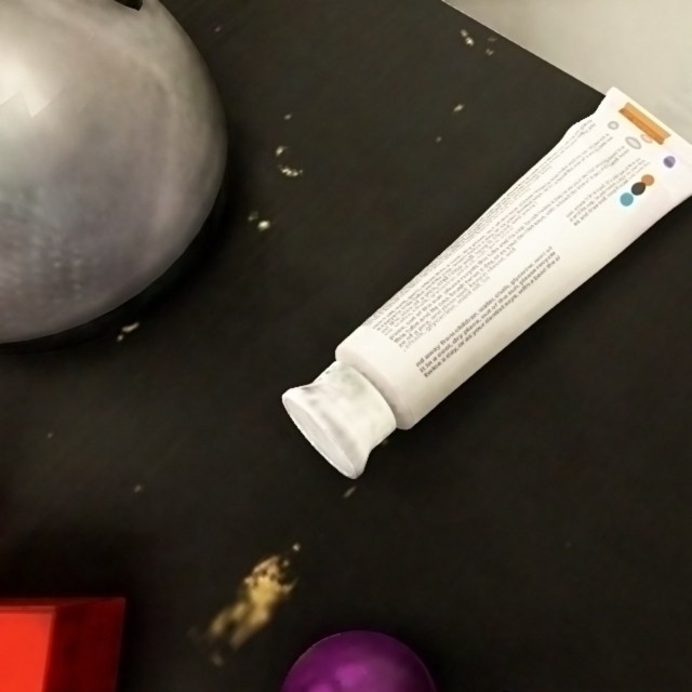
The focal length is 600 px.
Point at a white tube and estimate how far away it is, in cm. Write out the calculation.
Position in the image: (497, 292)
Edge pixels: (479, 217), (558, 302)
Apparent size = √((558 - 479)² + (302 - 217)²) = 116 px
Physical size ≈ 3.8 cm
Distance from the camera = focal length · physical size / apparent size = 600 · 3.8 / 116 = 19.7 cm
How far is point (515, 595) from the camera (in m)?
0.177
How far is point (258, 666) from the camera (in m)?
0.171
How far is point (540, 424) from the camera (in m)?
0.195
